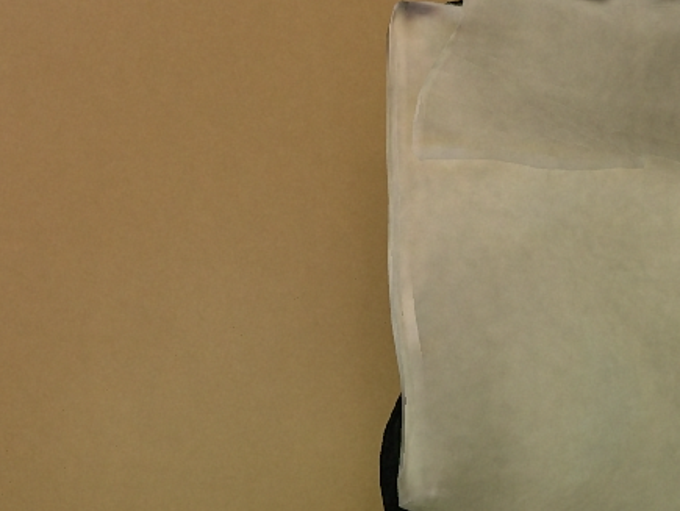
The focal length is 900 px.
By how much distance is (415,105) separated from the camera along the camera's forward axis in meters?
0.23

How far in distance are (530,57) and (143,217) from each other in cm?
14.0

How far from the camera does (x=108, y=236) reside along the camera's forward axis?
0.30 metres

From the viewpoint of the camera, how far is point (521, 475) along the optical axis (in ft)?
0.69

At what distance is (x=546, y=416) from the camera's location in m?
0.21

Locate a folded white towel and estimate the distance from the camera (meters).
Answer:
[657, 280], 0.235 meters

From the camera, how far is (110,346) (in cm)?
28.5

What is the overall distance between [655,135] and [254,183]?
136mm

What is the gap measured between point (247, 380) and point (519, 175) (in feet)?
0.37

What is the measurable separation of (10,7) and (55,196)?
0.07m

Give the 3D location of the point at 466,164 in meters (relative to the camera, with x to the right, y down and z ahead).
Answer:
(0.033, -0.023, 0.233)

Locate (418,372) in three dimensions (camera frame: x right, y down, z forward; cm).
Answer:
(1.9, 2.9, 22.0)

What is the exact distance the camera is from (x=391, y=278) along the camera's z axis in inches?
9.32

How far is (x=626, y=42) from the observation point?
0.22m

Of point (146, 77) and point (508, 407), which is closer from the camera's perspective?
point (508, 407)

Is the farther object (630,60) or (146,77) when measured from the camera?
(146,77)

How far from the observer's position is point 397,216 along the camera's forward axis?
23.5cm

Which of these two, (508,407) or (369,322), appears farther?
(369,322)
